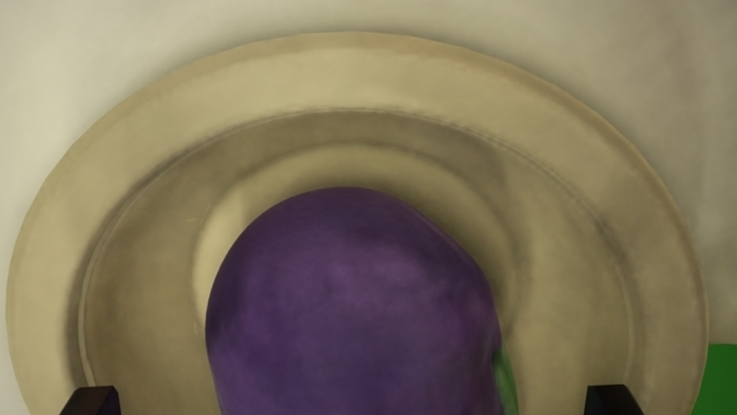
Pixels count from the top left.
What's the distance to point (395,399) from the camera position? Give it in cm. Return JSON.
Answer: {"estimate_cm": 13}
Not the pixel distance, the real one: how far is point (396,262) from point (731,271)? Give it in cm. Return JSON.
Answer: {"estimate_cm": 11}
Please identify which of point (396,262) and point (731,271) is nearest the camera. Return JSON.
Answer: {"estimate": "point (396,262)"}
Pick the nearer of point (423,241) and point (120,297). Return JSON.
Answer: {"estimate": "point (423,241)"}
Would you say point (122,108) sits under 6 centimeters away from the camera? Return JSON.
Answer: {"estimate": false}
Distance of point (120,297) relative to point (262,378)? Give it in cm. Return JSON.
Answer: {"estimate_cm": 6}
Need depth of point (262,378) from the camera. Give it in cm. Return JSON.
Answer: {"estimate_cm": 14}
